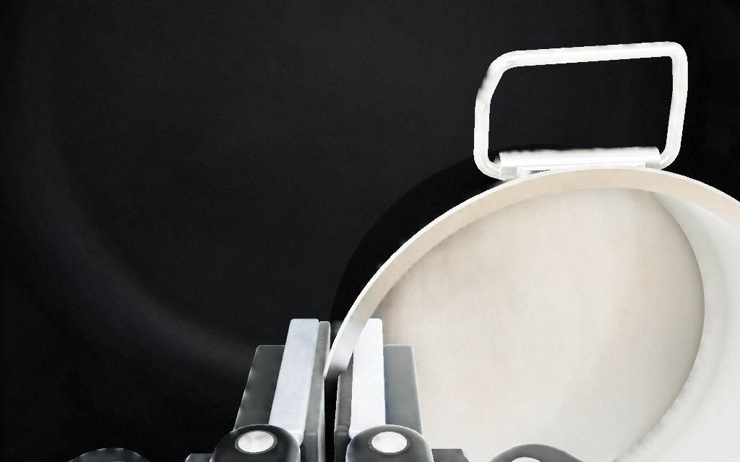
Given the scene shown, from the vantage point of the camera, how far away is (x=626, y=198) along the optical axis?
16.4cm

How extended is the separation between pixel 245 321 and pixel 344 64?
99 mm

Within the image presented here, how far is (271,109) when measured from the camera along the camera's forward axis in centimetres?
27.0

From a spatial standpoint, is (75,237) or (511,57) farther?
(75,237)

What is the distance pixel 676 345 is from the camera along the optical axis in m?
0.177

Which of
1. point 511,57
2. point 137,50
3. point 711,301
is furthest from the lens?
point 137,50

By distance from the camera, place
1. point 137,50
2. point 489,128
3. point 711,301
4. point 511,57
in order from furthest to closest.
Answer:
point 489,128
point 137,50
point 711,301
point 511,57

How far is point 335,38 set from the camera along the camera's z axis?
26.4 cm

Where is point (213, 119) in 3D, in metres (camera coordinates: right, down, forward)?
(-0.052, -0.037, 0.269)

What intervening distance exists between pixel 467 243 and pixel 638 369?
50mm

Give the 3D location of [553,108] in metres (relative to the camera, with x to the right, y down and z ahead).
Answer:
(0.063, -0.042, 0.280)

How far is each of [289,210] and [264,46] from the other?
2.22 inches

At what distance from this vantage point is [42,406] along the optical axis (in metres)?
0.234

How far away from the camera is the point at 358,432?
0.115m

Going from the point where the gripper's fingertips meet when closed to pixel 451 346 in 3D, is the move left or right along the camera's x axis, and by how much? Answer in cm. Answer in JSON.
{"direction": "right", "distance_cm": 2.4}

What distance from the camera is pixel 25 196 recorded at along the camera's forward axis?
263mm

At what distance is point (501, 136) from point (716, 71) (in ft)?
0.231

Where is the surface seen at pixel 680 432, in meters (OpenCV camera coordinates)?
(0.068, 0.045, 0.179)

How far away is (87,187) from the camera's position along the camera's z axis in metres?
0.272

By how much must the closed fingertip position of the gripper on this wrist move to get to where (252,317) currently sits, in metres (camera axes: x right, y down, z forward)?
(-0.036, 0.003, 0.135)

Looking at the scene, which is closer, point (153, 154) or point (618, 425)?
point (618, 425)

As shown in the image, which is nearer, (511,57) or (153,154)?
(511,57)

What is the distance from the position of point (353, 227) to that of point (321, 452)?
0.161m

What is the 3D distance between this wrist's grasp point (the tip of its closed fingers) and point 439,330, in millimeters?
25

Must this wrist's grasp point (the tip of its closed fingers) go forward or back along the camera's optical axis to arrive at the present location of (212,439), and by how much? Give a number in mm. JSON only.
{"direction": "forward", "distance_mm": 113}

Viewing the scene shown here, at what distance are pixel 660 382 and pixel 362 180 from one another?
5.19 inches

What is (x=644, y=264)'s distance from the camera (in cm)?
16.9
